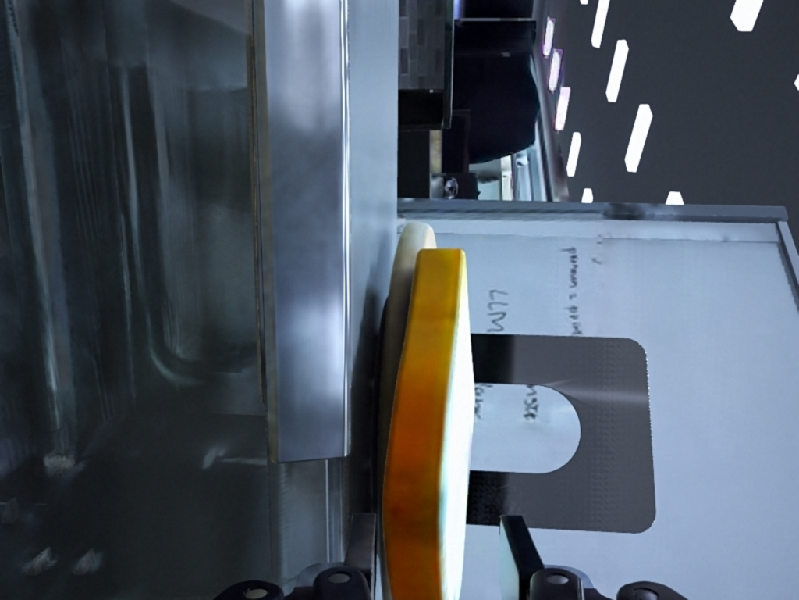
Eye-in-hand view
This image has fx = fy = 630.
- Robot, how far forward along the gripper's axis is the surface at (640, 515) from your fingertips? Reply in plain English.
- Only counting the approach direction, the surface at (640, 515) is forward of the fingertip plane by 18.1 centimetres.
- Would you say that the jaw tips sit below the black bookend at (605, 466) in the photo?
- Yes.
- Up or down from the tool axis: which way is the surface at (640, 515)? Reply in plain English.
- For pointing at the surface at (640, 515), the required vertical shift in the gripper's own frame is down.
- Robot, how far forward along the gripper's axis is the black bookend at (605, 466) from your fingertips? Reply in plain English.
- Only counting the approach direction, the black bookend at (605, 466) is forward of the fingertip plane by 19.2 centimetres.
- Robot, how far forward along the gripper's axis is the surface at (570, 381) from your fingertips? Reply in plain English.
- Only counting the approach direction, the surface at (570, 381) is forward of the fingertip plane by 21.0 centimetres.
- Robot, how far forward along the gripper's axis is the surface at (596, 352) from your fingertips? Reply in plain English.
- Only counting the approach direction, the surface at (596, 352) is forward of the fingertip plane by 21.5 centimetres.
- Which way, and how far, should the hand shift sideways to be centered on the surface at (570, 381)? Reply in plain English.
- The left/right gap between the gripper fingers and the surface at (570, 381) measures 9.7 centimetres to the right.
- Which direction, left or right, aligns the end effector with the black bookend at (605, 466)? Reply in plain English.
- Measured against the claw, the black bookend at (605, 466) lies right.
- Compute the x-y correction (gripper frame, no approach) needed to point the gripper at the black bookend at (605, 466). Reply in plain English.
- The in-plane displacement from the gripper axis to the black bookend at (605, 466) amounts to 11.4 centimetres to the right and 3.9 centimetres down.
